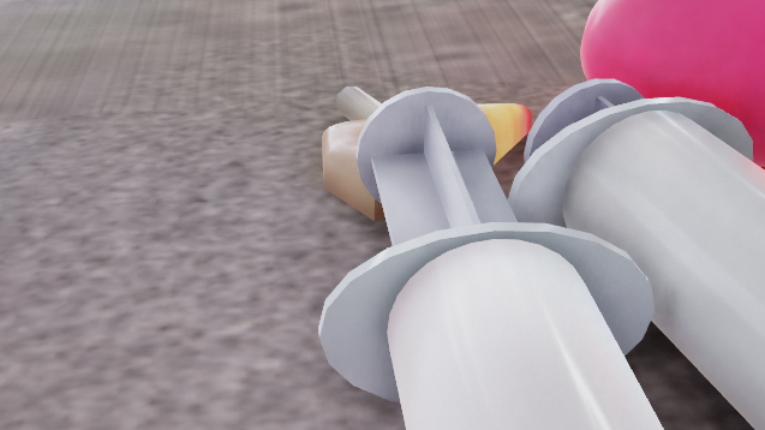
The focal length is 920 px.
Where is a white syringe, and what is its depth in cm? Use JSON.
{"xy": [561, 395], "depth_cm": 10.9}
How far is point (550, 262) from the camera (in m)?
0.136
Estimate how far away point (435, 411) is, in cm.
11.8
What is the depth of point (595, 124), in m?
0.173
